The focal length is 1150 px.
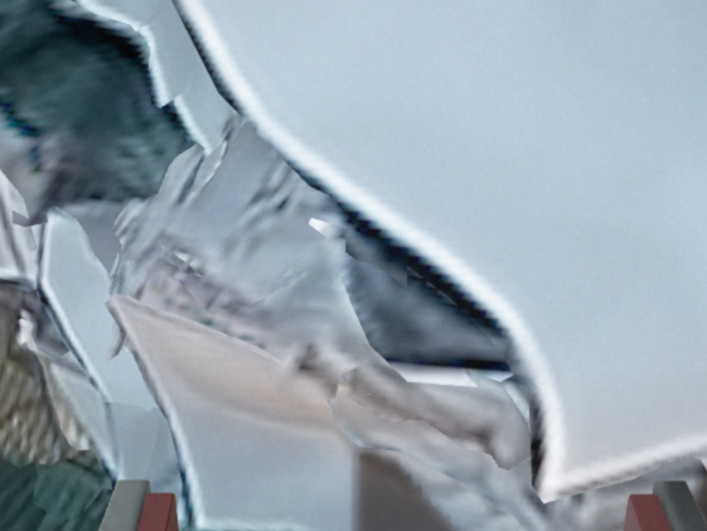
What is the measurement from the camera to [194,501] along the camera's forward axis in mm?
206

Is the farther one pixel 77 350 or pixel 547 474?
pixel 77 350

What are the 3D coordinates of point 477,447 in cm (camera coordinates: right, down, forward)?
(2.0, 2.9, 18.4)

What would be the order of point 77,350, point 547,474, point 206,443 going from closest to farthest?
point 547,474, point 206,443, point 77,350

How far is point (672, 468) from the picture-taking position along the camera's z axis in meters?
0.184

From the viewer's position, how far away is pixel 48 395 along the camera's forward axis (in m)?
0.238

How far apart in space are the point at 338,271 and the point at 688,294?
57mm

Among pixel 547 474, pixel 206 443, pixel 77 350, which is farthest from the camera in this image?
pixel 77 350

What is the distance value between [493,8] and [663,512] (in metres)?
0.112

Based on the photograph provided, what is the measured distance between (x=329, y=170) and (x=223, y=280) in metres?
0.026

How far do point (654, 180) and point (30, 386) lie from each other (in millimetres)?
135

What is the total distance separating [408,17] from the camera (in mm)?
207

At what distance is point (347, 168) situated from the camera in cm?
19.6

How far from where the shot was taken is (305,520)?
0.200 metres

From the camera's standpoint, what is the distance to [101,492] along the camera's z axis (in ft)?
0.755

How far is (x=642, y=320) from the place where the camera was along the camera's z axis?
7.33 inches

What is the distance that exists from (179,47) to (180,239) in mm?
84

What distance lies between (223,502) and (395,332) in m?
0.048

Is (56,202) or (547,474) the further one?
(56,202)

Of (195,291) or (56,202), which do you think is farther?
(56,202)

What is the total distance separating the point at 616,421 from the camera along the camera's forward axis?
0.180 metres

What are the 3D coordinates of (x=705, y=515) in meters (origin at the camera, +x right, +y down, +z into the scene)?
(0.057, 0.041, 0.186)

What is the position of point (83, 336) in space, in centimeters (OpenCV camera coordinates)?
(-5.4, 1.4, 22.8)
